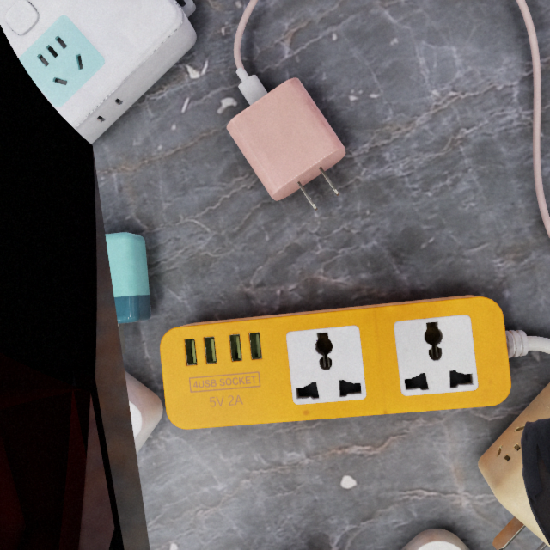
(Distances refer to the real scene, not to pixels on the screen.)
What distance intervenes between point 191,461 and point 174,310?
0.259 feet

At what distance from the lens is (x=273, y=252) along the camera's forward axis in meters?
0.33

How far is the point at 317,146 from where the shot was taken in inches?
11.73

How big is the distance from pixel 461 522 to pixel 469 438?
41 millimetres

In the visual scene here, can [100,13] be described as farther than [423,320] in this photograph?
Yes

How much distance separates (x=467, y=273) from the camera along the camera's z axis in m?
0.31

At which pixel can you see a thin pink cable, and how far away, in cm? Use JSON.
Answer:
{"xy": [539, 182], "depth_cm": 30.5}

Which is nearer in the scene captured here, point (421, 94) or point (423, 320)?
point (423, 320)

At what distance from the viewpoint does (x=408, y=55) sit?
0.32 metres

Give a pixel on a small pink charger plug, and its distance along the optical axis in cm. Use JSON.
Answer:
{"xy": [262, 131], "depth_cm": 30.2}

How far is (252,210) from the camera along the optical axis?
0.33 m

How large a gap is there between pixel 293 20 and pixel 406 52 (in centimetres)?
6.0

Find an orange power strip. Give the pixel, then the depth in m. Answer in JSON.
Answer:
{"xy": [239, 357], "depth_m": 0.300}

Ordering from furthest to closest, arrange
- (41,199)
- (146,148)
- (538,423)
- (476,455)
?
(146,148)
(476,455)
(538,423)
(41,199)

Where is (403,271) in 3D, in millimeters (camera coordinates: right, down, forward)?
(64, -2, 318)

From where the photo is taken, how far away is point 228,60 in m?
0.33

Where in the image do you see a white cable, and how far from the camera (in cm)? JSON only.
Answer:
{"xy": [538, 344], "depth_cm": 29.4}

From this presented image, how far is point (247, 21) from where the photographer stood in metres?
0.33

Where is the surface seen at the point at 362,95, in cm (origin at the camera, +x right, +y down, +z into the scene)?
(4.4, -9.1, 32.2)

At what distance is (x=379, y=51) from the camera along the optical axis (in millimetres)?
322

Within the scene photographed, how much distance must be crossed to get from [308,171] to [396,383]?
107mm
